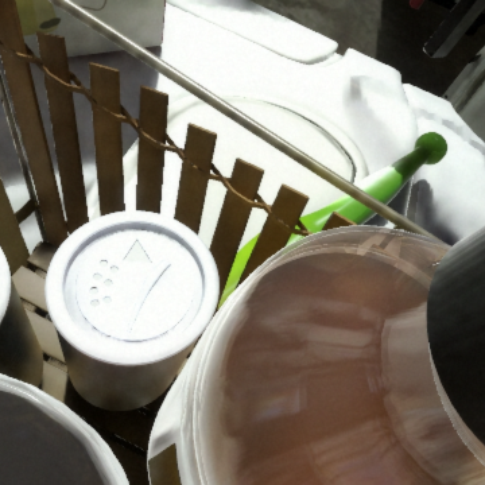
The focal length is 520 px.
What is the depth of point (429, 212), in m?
0.330
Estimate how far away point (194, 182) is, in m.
0.179
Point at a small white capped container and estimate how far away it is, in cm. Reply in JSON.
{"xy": [112, 301], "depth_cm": 12.9}
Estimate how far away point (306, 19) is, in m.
1.705
